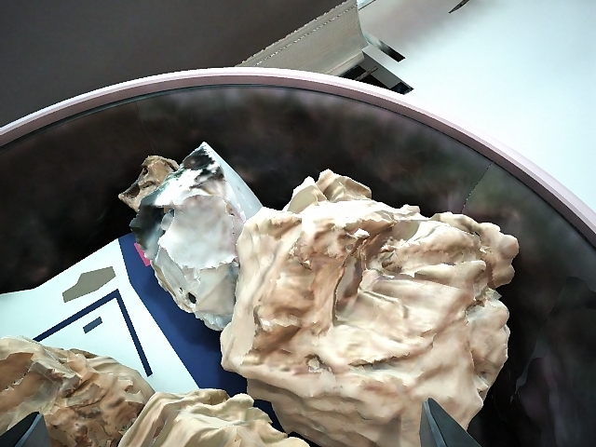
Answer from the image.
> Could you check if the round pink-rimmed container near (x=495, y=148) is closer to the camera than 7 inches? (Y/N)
Y
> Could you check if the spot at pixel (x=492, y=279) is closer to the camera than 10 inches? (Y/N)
Y
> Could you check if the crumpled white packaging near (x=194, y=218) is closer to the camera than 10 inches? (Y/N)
Y
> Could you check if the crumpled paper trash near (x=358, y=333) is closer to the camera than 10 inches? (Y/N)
Y
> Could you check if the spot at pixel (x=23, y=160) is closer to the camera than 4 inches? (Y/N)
N
